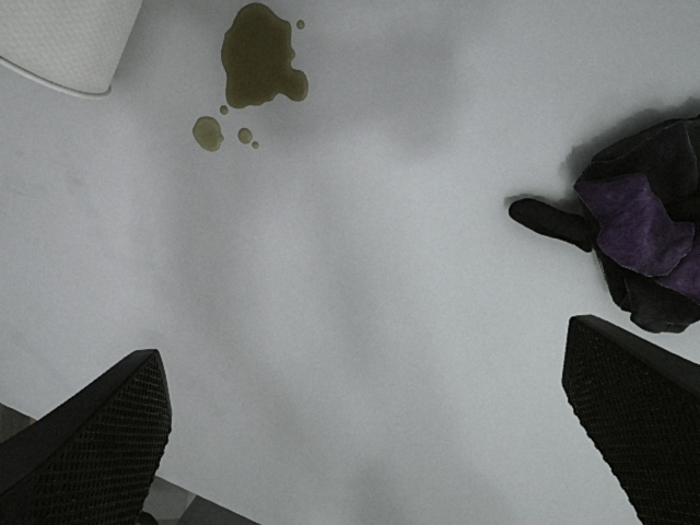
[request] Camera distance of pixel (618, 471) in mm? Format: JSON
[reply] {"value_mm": 107}
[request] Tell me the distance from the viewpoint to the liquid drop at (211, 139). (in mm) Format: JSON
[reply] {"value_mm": 291}
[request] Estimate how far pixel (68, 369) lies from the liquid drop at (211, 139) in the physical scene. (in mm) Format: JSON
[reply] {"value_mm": 231}
